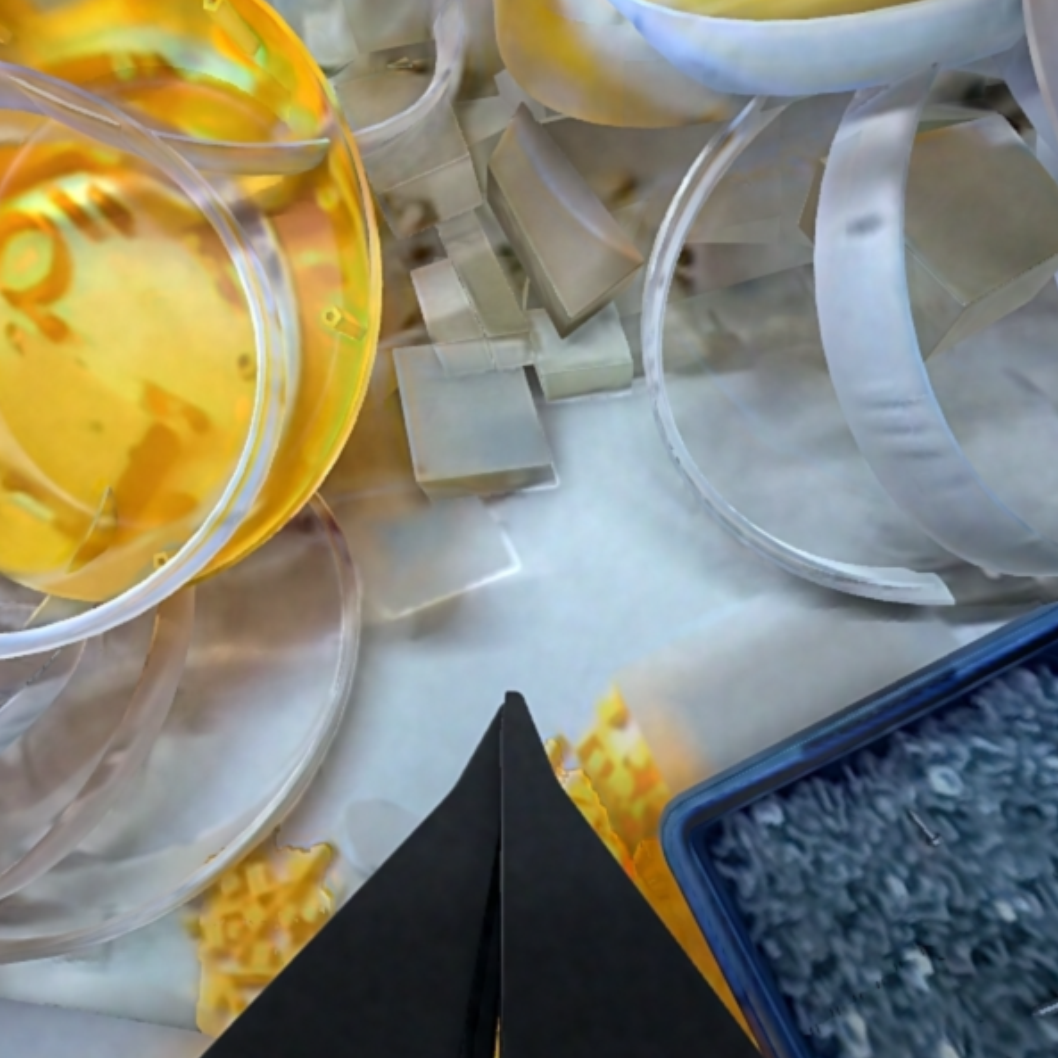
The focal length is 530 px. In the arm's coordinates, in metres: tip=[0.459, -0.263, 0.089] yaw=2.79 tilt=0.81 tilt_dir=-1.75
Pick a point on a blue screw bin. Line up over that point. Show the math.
Blue screw bin: at (1016, 643)
Going straight down, the gripper lands at: (561, 728)
Offset right in the image: about 0.115 m
Offset up in the image: about 0.022 m
Image right, in the arm's axes = (cos(yaw), sin(yaw)) = (cos(2.79), sin(2.79)) = (-0.939, 0.344)
Image up, in the arm's axes = (-sin(yaw), cos(yaw)) = (-0.344, -0.939)
Move = offset right * image right + offset up * image up = 0.115 * (-0.939, 0.344) + 0.022 * (-0.344, -0.939) = (-0.116, 0.019) m
Goal = tip + move = (0.459, -0.263) + (-0.116, 0.019) = (0.343, -0.244) m
Length of the move = sqrt((-0.116)^2 + 0.019^2) = 0.118 m
Lined up to begin with (within 0.02 m)? 0.118 >= 0.02, so no
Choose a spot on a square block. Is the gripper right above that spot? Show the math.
Square block: at (454, 441)
Going straight down, the gripper lands at: (561, 728)
Offset right in the image: about -0.043 m
Offset up in the image: about 0.110 m
Image right, in the arm's axes = (cos(yaw), sin(yaw)) = (cos(2.79), sin(2.79)) = (-0.939, 0.344)
Image up, in the arm's axes = (-sin(yaw), cos(yaw)) = (-0.344, -0.939)
Move = offset right * image right + offset up * image up = -0.043 * (-0.939, 0.344) + 0.110 * (-0.344, -0.939) = (0.003, -0.118) m
Goal = tip + move = (0.459, -0.263) + (0.003, -0.118) = (0.462, -0.381) m
Length of the move = sqrt(0.003^2 + (-0.118)^2) = 0.118 m
Lined up (within 0.02 m)? 0.118 >= 0.02, so no
